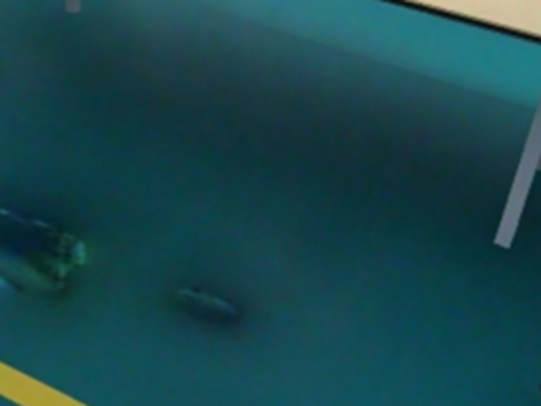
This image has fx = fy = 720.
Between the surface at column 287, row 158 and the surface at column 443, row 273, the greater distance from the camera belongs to the surface at column 287, row 158.
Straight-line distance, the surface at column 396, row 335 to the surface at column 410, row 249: 0.32 m.
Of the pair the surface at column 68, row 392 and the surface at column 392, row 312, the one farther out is the surface at column 392, row 312.
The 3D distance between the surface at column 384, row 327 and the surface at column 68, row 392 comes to 0.67 m.
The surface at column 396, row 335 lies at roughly 1.61 m from the camera.
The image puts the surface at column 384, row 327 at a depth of 1.63 m.
